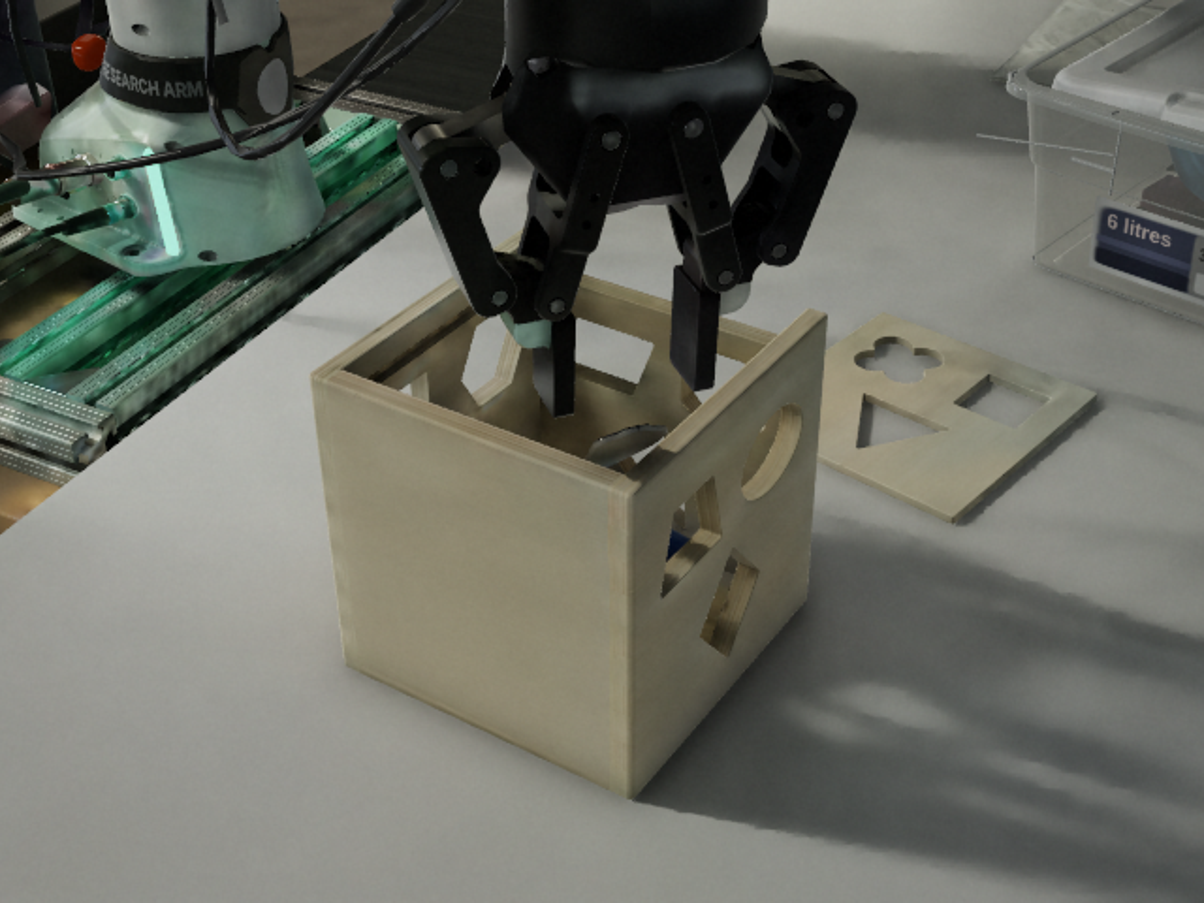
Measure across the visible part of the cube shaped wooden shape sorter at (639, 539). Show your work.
Real size ≈ 19.8 cm
Opposite edges: (325, 516), (810, 552)
Size in pixels = √((810 − 325)² + (552 − 516)²) = 486 px
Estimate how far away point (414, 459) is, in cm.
61.3
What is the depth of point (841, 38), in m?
1.26
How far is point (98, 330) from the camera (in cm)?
111.5
